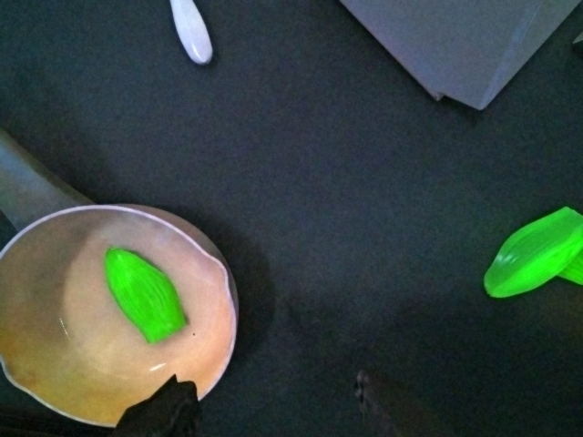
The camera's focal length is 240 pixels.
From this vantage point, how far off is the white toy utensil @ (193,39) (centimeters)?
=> 11.7
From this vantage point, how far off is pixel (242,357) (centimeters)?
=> 15.7
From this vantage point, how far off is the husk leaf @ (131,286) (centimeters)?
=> 13.4
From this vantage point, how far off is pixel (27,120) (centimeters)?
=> 12.8
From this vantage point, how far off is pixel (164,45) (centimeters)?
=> 12.4
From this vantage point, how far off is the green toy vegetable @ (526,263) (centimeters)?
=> 14.1
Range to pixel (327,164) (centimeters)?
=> 13.7
